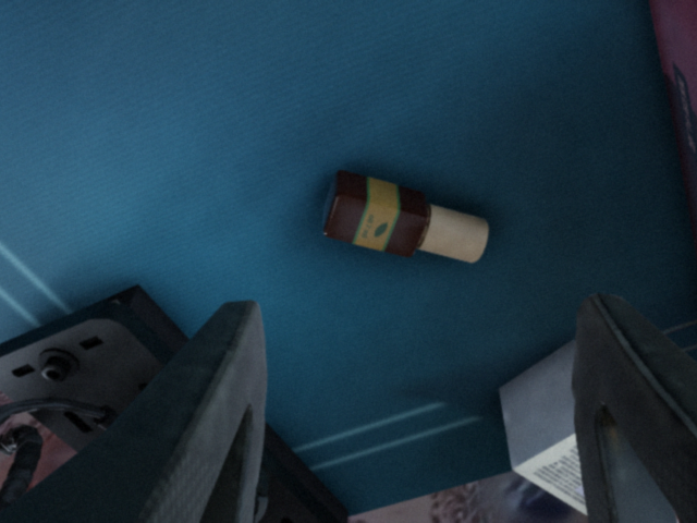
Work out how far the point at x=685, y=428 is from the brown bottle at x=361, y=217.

7.3 inches

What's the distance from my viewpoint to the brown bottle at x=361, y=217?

Maybe 9.8 inches.

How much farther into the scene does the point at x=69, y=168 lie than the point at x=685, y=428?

Around 7.7 inches deeper.

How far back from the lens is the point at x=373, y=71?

The camera is 9.3 inches from the point at x=373, y=71.

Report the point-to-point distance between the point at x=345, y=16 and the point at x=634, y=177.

Looks like 4.6 inches.

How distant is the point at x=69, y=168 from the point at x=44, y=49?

Just about 1.8 inches.

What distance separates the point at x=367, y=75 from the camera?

Roughly 9.3 inches from the viewpoint.

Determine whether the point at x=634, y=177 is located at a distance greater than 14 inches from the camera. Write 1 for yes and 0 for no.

0

